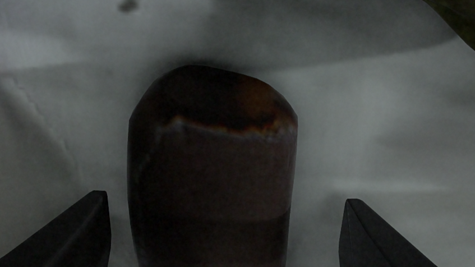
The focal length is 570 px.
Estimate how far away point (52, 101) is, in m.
0.123
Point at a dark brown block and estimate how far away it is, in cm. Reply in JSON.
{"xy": [198, 123], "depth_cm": 9.4}
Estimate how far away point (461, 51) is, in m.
0.104
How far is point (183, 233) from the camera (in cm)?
10.4
